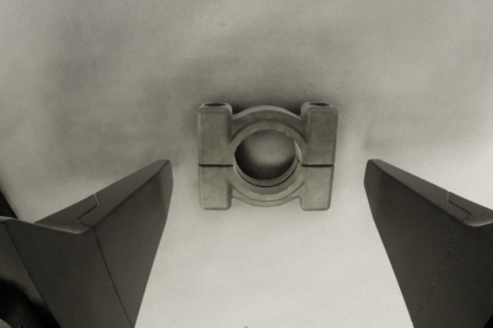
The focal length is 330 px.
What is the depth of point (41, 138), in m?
0.12
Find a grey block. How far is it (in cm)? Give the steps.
Pixel: (218, 174)
Opposite edges: (197, 156), (335, 156)
Size in the image = 335 − 197 = 138 px
Physical size ≈ 4.7 cm
Distance from the camera = focal length × physical size / size in the image = 330 × 4.7 / 138 = 11.2 cm
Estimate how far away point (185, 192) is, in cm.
12.8
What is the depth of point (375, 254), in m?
0.14
